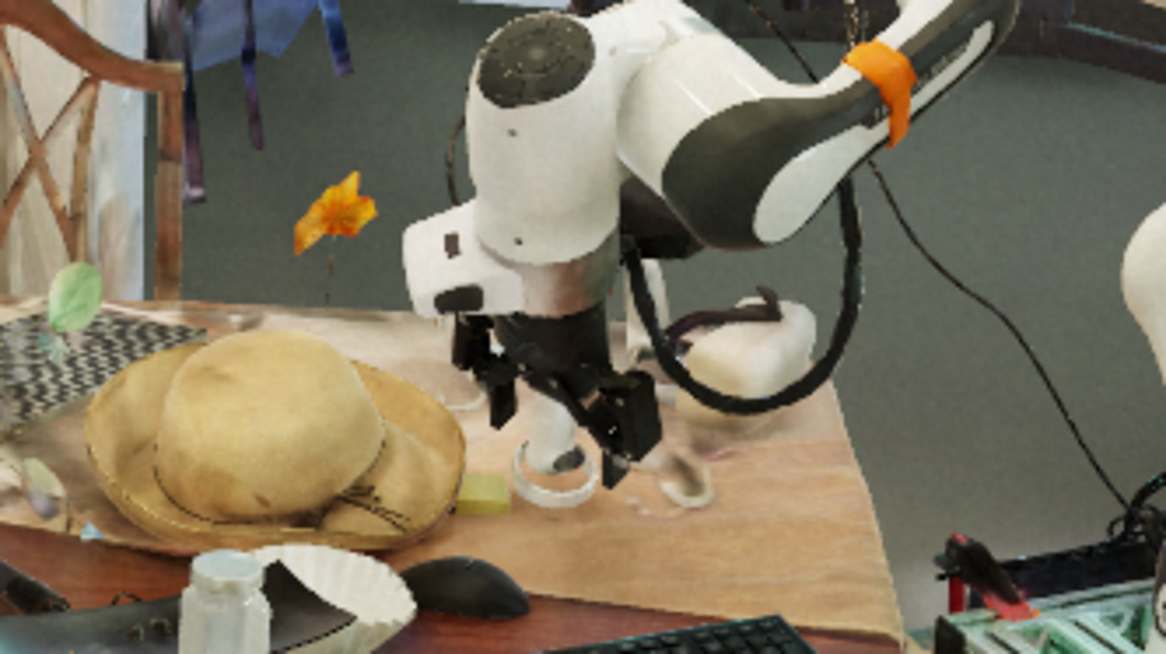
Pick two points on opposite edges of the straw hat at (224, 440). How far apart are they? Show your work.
True size ≈ 31.9 cm
Opposite edges: (87, 444), (464, 435)
Apparent size = √((464 - 87)² + (444 - 435)²) = 377 px
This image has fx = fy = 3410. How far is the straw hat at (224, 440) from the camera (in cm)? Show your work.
Distance = focal length · true size / apparent size = 3410 · 31.9 / 377 = 288.5 cm
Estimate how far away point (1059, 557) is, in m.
2.78
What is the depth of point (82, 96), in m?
3.69
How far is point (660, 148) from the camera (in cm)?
199.6
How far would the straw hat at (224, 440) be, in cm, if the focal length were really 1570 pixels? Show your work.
Distance = focal length · true size / apparent size = 1570 · 31.9 / 377 = 132.8 cm
